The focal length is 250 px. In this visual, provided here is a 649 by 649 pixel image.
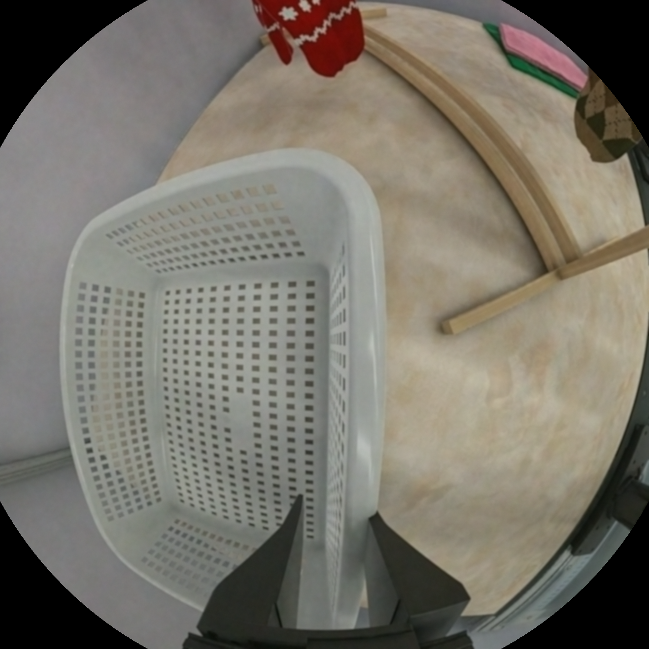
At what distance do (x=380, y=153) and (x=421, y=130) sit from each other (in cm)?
6.4

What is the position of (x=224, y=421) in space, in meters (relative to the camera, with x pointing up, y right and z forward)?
(-0.091, -0.094, 0.217)

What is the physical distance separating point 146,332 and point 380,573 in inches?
11.13

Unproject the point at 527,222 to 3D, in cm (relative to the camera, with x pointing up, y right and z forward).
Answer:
(9.5, 18.9, 17.1)

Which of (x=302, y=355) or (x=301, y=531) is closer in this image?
(x=301, y=531)

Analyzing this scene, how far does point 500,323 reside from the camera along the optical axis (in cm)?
18.3

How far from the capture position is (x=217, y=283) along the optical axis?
22.7 cm

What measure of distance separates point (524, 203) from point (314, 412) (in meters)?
0.272

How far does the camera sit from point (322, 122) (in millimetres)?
226

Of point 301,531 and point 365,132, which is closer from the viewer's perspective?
point 301,531

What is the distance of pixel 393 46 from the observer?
17.4 centimetres

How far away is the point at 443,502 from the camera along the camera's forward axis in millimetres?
179

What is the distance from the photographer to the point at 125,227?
14.7cm

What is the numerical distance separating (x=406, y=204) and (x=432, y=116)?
137 mm

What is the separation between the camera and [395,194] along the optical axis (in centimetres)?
20.6

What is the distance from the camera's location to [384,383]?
3.76 inches

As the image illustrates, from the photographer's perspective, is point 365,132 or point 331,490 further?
point 365,132
